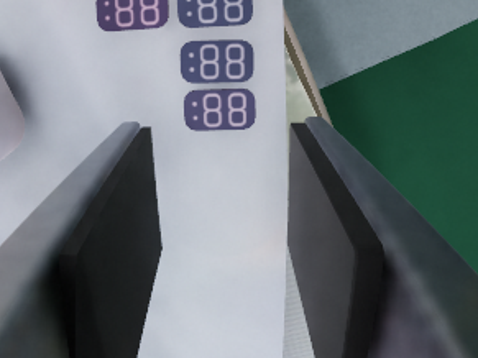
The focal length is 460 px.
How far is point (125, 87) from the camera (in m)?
0.111
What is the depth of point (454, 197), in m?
0.969
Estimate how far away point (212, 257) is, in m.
0.131
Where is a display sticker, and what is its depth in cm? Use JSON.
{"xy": [119, 5], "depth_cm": 10.2}
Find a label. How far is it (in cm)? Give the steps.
Pixel: (239, 68)
Endpoints: (181, 61), (254, 61)
Apparent size = 254 - 181 = 73 px
Real size ~ 1.8 cm
Distance = focal length * real size / apparent size = 460 * 1.8 / 73 = 11.3 cm
